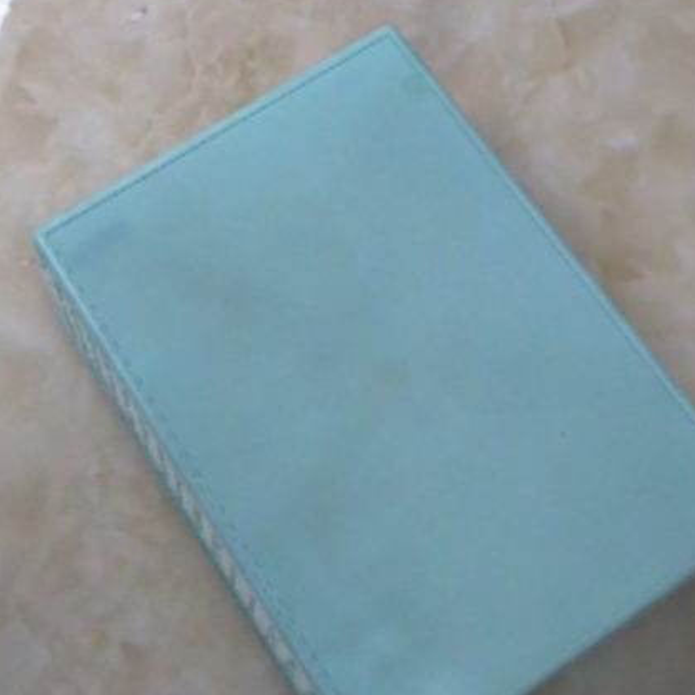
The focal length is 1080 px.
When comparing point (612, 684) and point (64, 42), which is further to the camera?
point (64, 42)

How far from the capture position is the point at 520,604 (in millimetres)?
421

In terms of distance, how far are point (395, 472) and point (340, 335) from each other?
6.1 centimetres

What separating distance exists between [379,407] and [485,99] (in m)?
0.220

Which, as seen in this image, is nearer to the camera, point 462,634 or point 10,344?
point 462,634

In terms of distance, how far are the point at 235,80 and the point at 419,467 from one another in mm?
256

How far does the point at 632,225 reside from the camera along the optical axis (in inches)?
22.21

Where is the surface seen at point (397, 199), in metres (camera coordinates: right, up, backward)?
(0.021, 0.064, -0.469)

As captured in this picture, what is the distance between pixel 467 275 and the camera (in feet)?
1.510

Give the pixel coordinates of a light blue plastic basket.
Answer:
[452, 435]

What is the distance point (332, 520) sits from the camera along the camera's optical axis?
42.7 cm

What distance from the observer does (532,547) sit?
0.428 metres

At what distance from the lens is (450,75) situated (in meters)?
0.585

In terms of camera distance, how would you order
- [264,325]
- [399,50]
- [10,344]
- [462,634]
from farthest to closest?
[10,344]
[399,50]
[264,325]
[462,634]

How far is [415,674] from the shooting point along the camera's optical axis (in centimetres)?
41.1

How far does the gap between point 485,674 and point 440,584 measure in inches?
1.46

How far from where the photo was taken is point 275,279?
455 mm

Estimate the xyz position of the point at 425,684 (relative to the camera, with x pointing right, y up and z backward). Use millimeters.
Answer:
(29, -128, -410)
